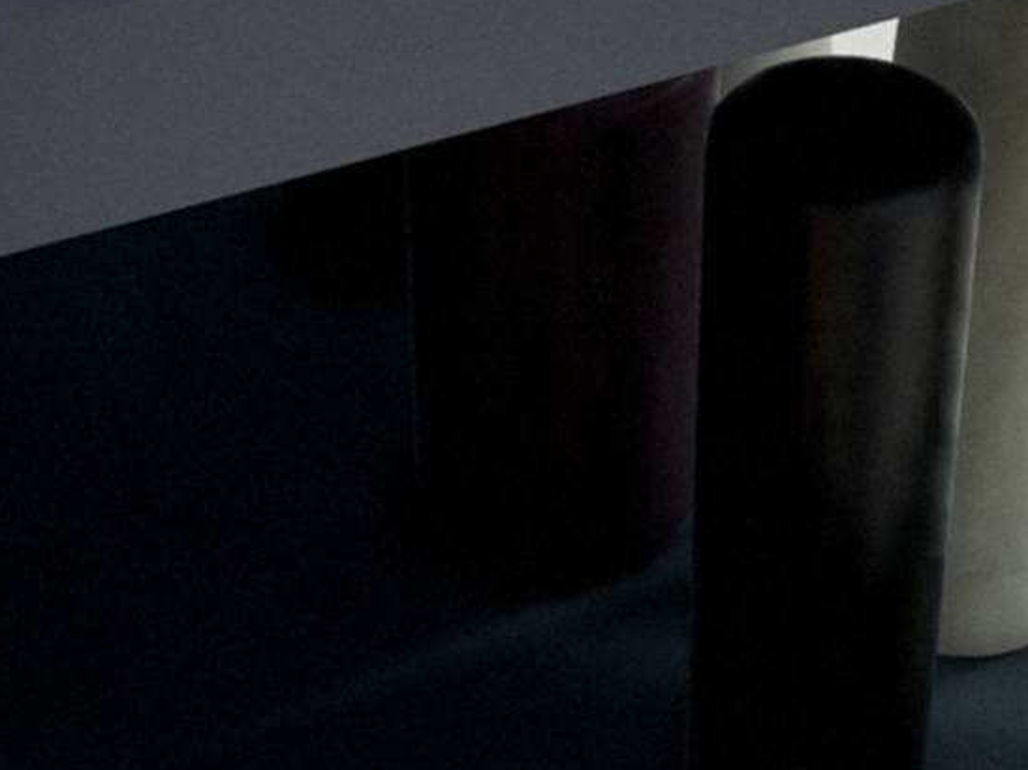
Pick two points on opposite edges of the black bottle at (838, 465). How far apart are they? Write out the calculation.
Physical size: about 4.3 cm
Endpoints: (695, 458), (954, 471)
Apparent size = sqrt((954 - 695)^2 + (471 - 458)^2) = 259 px
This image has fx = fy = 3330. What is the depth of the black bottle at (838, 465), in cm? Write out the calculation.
Depth = focal length * physical size / apparent size = 3330 * 4.3 / 259 = 55.3 cm
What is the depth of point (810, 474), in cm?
54.0
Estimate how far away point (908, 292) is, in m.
0.520
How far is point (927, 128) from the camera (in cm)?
52.0
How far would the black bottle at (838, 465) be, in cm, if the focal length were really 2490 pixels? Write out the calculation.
Depth = focal length * physical size / apparent size = 2490 * 4.3 / 259 = 41.3 cm
